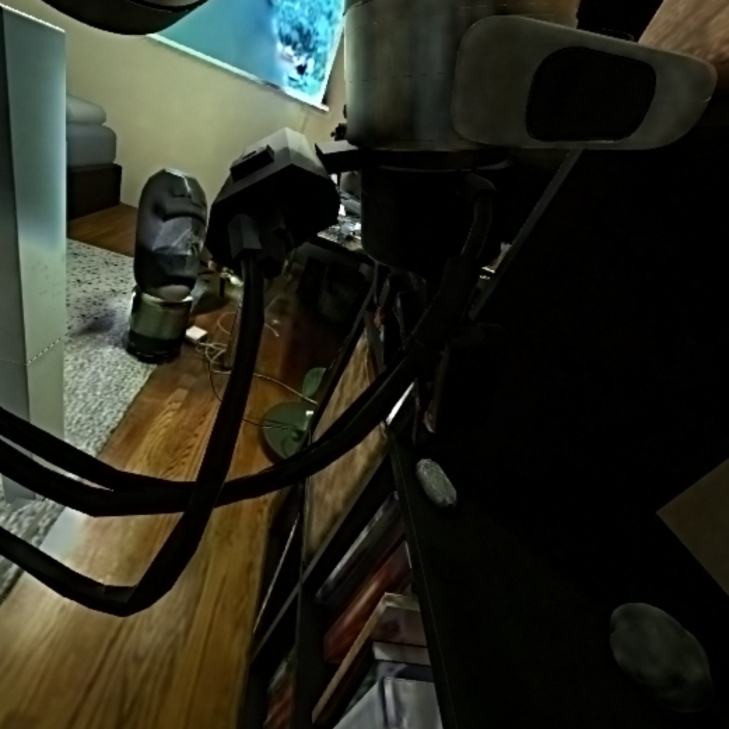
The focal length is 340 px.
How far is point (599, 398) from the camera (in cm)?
36.9
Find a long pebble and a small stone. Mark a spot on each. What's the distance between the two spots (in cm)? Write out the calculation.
Long pebble: pixel (428, 482), depth ~ 34.9 cm
Small stone: pixel (663, 649), depth ~ 25.2 cm
Offset across the image ~ 16.4 cm
Depth offset = 34.9 - 25.2 = 9.7 cm
Distance = sqrt(offset across the image**2 + depth offset**2) = sqrt(16.4**2 + 9.7**2) = 19.1 cm
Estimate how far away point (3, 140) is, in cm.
43.8
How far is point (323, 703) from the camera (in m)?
0.420
